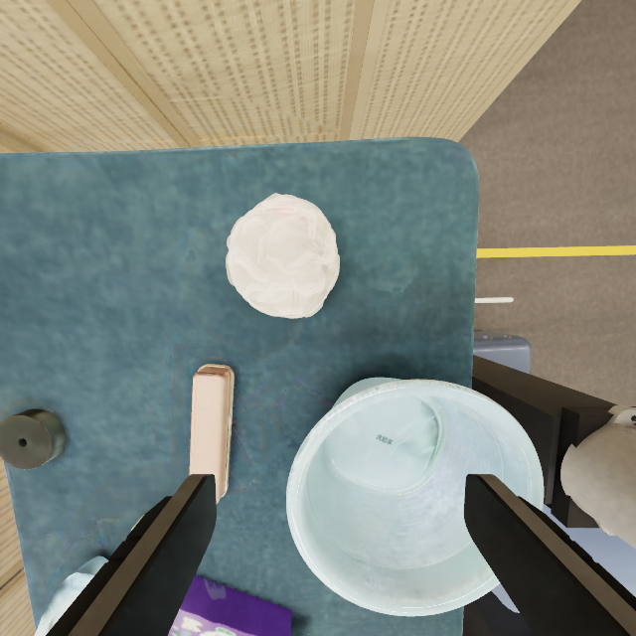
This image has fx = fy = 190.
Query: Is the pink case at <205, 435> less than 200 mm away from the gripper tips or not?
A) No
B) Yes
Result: A
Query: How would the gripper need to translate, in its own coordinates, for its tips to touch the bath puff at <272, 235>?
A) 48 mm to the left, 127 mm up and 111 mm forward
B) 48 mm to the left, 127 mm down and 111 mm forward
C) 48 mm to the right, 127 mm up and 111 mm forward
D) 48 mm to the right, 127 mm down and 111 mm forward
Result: A
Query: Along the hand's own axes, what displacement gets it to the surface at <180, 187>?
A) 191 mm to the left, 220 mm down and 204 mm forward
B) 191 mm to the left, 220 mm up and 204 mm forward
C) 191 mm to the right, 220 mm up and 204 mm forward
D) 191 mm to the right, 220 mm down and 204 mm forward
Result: B
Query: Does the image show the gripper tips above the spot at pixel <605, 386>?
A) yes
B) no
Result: B
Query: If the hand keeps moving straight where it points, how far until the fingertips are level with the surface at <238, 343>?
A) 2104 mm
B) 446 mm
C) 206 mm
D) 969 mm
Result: C
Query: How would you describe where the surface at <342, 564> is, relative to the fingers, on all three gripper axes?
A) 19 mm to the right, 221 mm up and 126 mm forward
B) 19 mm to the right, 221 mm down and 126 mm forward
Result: B
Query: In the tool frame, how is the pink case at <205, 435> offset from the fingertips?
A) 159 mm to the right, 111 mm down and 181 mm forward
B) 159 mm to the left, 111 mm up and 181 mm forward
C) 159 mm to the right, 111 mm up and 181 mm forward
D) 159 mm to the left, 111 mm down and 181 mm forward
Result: D
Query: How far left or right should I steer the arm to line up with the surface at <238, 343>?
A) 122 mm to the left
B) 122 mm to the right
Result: A
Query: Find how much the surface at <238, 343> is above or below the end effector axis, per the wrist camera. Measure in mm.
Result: 9 mm up
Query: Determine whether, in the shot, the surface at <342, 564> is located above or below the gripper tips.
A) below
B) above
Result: A
